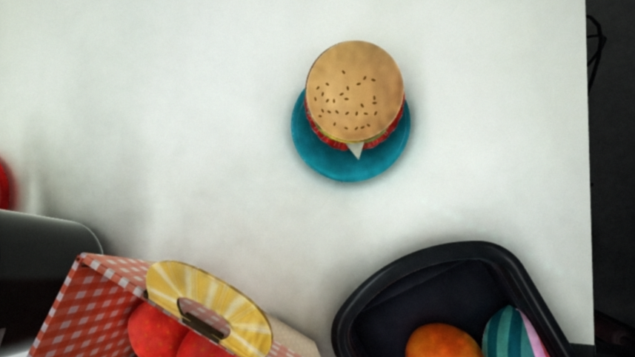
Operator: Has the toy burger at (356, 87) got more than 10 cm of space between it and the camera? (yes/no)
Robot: yes
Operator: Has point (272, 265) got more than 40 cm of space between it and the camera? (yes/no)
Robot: no
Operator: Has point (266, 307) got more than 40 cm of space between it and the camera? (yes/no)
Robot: no
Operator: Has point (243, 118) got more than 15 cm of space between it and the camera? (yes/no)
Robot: yes
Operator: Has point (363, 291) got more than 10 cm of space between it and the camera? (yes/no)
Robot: yes
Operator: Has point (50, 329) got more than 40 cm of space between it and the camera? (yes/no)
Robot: no
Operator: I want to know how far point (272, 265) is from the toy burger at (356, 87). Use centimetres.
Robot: Looks like 16.6 cm.
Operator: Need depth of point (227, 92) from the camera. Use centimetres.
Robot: Maybe 27.1 cm.
